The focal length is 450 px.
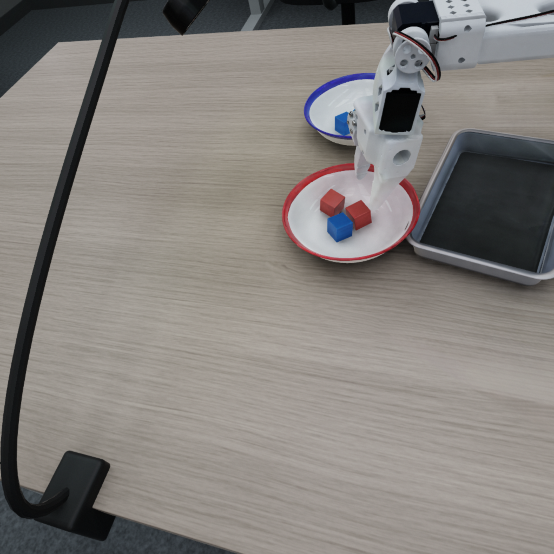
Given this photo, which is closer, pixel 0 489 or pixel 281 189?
pixel 281 189

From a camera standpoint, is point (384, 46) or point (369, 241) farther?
point (384, 46)

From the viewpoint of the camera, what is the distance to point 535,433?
1.111 ft

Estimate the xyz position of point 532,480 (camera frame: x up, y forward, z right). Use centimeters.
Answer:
(-14.5, 32.0, 18.2)

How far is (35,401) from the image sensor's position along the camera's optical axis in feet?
1.42

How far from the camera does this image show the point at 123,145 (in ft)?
2.22

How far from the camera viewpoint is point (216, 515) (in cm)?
34.3

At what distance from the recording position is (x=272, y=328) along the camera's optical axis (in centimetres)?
43.5

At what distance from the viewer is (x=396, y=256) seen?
0.46m

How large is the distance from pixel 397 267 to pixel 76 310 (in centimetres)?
34.8

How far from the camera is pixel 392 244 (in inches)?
16.86

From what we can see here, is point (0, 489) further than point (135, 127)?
Yes

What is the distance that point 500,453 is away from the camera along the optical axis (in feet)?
1.10

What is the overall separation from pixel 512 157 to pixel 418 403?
0.32 m

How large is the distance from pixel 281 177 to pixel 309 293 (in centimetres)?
18.6

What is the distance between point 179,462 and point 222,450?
3.7cm

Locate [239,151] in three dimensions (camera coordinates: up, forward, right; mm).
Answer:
(173, 617, -51)

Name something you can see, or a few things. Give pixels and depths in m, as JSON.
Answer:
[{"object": "red block", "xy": [360, 212], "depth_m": 0.470}, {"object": "blue block", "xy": [336, 226], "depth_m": 0.463}]
